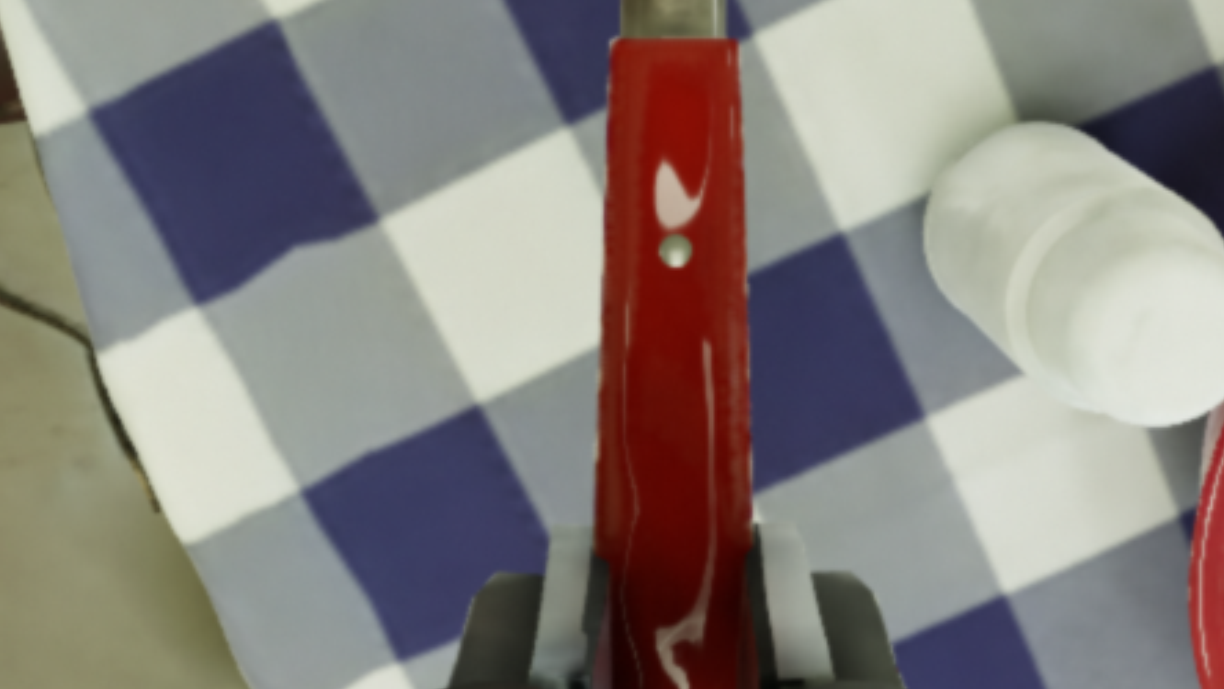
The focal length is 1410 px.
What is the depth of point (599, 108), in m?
0.28
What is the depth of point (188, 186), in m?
0.27
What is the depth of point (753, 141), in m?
0.28
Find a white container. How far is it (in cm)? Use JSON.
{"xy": [1123, 263], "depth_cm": 21.5}
